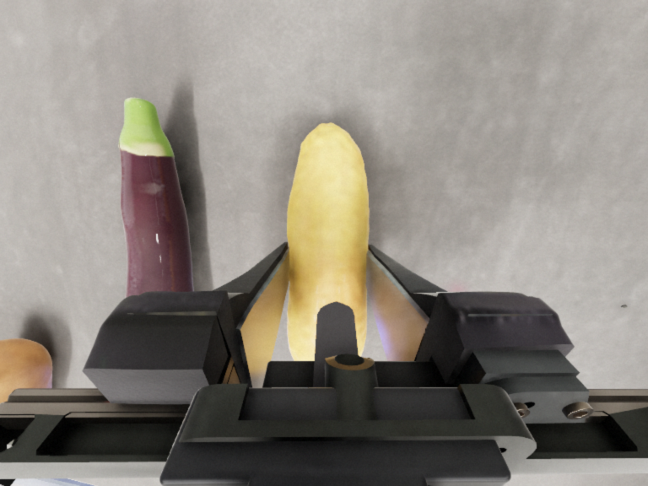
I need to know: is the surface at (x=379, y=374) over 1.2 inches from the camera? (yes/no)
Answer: yes
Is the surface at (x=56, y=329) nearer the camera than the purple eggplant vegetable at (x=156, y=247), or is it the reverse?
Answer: the purple eggplant vegetable at (x=156, y=247)
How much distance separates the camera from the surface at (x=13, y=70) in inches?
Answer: around 6.6 inches
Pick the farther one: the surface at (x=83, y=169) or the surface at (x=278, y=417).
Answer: the surface at (x=83, y=169)
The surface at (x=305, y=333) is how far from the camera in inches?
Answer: around 4.5 inches
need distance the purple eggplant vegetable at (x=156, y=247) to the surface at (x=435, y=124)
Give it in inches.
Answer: around 6.9 inches
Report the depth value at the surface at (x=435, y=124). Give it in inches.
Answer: around 5.2 inches
